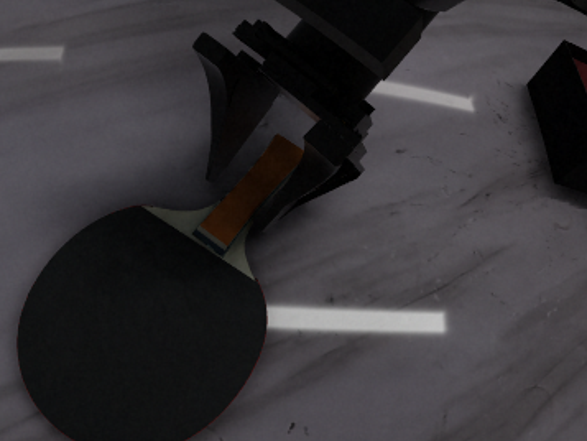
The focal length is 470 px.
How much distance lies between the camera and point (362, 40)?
0.538 ft

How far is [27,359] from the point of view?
0.812 ft

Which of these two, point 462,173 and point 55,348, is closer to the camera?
point 55,348

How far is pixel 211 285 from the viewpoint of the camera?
292 millimetres

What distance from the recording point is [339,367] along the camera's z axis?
0.30 meters

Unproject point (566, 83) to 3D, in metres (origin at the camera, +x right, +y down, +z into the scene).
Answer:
(0.274, -0.136, 0.407)

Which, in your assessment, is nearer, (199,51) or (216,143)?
(199,51)

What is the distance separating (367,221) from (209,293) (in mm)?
132

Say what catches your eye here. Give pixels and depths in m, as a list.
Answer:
- black ping pong bat (152, 323): 0.275 m

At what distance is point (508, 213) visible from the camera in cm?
38.9

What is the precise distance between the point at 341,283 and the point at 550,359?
0.633ft

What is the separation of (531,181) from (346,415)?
0.28 m

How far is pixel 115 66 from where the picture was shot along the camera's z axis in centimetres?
36.3

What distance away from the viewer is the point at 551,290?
14.48 inches

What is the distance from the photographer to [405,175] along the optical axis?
0.38 meters

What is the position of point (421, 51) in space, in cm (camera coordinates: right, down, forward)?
(13.4, -17.0, 45.2)

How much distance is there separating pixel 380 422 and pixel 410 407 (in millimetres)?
24

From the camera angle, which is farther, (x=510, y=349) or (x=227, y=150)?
(x=510, y=349)
